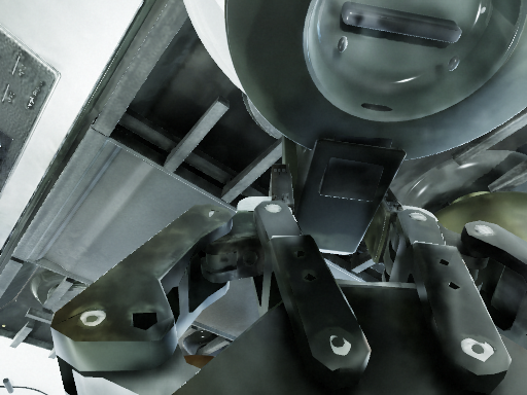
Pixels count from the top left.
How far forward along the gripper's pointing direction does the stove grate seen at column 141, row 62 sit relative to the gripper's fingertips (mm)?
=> 133
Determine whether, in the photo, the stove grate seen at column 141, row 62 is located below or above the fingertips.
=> above
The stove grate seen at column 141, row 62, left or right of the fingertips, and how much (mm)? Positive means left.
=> 106
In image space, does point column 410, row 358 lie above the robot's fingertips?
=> no
